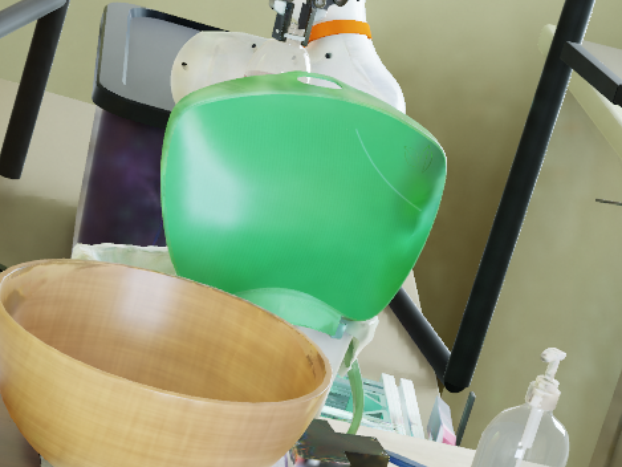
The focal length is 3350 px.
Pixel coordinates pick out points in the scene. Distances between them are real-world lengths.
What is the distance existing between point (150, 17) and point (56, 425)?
66.74 inches

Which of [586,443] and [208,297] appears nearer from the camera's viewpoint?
[208,297]

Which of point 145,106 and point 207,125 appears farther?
point 145,106

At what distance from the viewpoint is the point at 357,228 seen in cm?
296.9

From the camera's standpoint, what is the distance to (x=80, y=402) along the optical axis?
2558mm

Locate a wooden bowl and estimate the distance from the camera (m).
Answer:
(139, 341), 2.802 m

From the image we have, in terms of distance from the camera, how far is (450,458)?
3.46 metres

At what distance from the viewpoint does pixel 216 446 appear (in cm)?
257.4

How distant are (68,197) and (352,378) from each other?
4.090ft

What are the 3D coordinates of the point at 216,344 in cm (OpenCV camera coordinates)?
(-7.9, 9.2, 279.8)

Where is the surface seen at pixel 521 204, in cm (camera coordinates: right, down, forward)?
(25.0, -3.4, 398.1)

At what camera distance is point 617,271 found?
4988mm

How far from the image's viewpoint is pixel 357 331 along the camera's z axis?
3024 millimetres

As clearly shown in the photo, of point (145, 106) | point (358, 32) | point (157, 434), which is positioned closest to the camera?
point (157, 434)

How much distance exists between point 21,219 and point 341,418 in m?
0.64

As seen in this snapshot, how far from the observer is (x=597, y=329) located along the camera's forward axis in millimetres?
5016

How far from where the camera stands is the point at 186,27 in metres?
4.24

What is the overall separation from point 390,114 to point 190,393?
1.154ft
